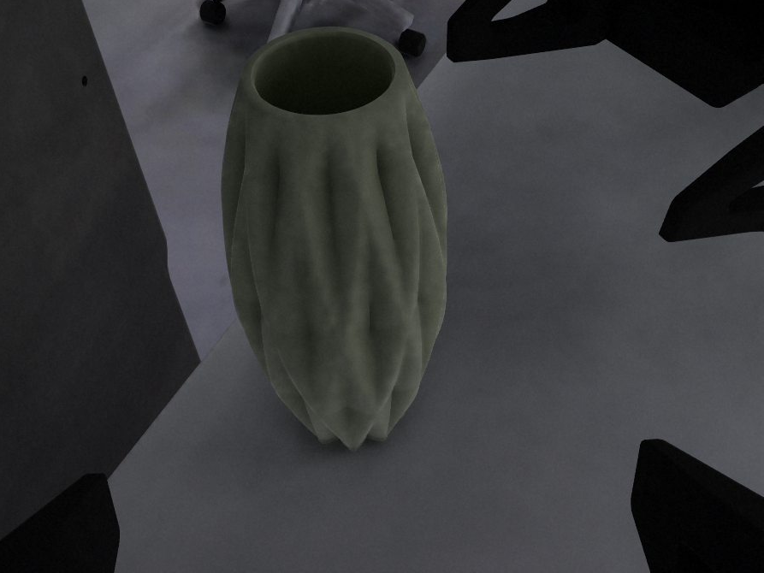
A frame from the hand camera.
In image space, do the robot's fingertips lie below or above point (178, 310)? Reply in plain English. The robot's fingertips appear below point (178, 310) in the frame.
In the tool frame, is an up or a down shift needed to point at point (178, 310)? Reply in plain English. Go down.
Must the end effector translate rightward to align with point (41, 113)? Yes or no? no
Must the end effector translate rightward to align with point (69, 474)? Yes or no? no
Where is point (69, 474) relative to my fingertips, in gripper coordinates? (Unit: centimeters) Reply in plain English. Move 11.8 cm left, 13.9 cm down and 14.7 cm forward.
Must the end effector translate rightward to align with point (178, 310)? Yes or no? no
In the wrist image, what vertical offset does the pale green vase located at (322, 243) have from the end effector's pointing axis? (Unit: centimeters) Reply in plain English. Just 2.2 cm up.
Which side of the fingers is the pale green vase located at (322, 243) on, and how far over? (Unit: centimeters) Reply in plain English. Approximately 0.8 cm left.
